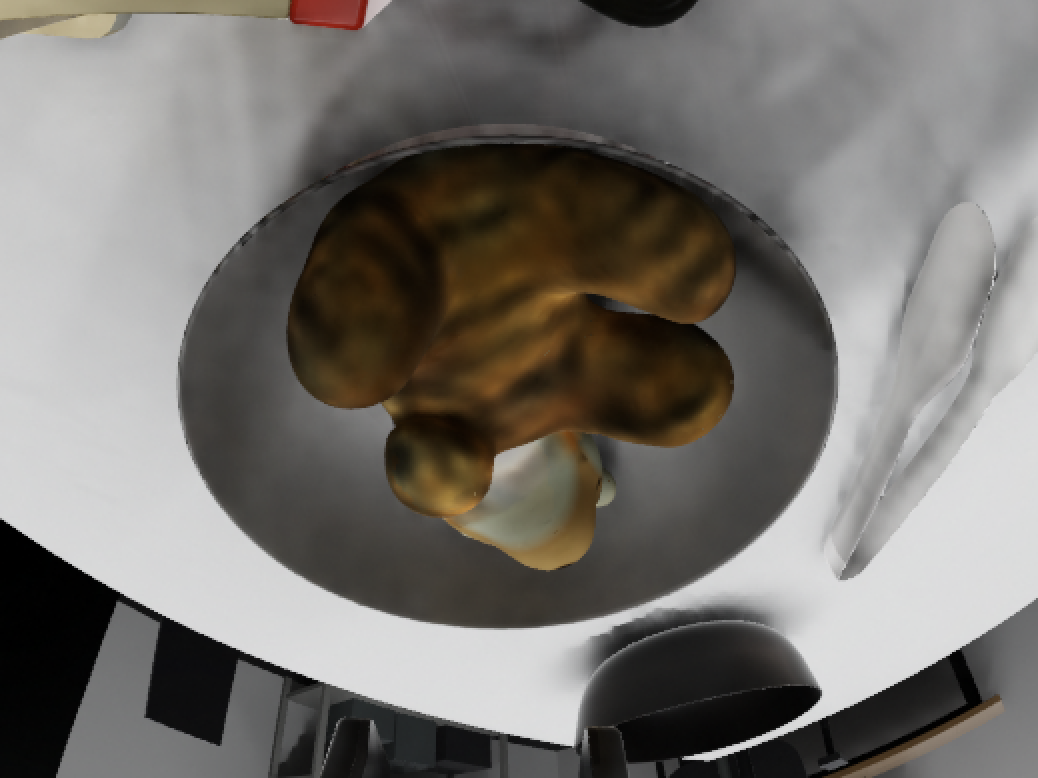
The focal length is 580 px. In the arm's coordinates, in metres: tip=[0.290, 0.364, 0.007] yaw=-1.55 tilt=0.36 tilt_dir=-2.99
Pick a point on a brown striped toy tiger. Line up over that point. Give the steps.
Brown striped toy tiger: at (509, 459)
Where the gripper would land: (482, 452)
Offset right in the image ~ 0.008 m
Offset up in the image ~ -0.013 m
Image right, in the arm's axes = (cos(yaw), sin(yaw)) = (cos(-1.55), sin(-1.55)) = (0.021, -1.000)
Image up, in the arm's axes = (-sin(yaw), cos(yaw)) = (1.000, 0.021)
Move = offset right * image right + offset up * image up = 0.008 * (0.021, -1.000) + (-0.013) * (1.000, 0.021) = (-0.013, -0.008) m
Goal = tip + move = (0.290, 0.364) + (-0.013, -0.008) = (0.277, 0.356) m
Distance to move = sqrt((-0.013)**2 + (-0.008)**2) = 0.015 m
Lined up before the move (within 0.02 m)? 0.015 < 0.02, so yes
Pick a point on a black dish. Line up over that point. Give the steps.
Black dish: at (713, 679)
Where the gripper would land: (482, 452)
Offset right in the image ~ 0.115 m
Offset up in the image ~ -0.192 m
Image right, in the arm's axes = (cos(yaw), sin(yaw)) = (cos(-1.55), sin(-1.55)) = (0.021, -1.000)
Image up, in the arm's axes = (-sin(yaw), cos(yaw)) = (1.000, 0.021)
Move = offset right * image right + offset up * image up = 0.115 * (0.021, -1.000) + (-0.192) * (1.000, 0.021) = (-0.190, -0.119) m
Goal = tip + move = (0.290, 0.364) + (-0.190, -0.119) = (0.100, 0.245) m
Distance to move = sqrt((-0.190)**2 + (-0.119)**2) = 0.224 m
Lined up before the move (within 0.02 m)? 0.224 >= 0.02, so no
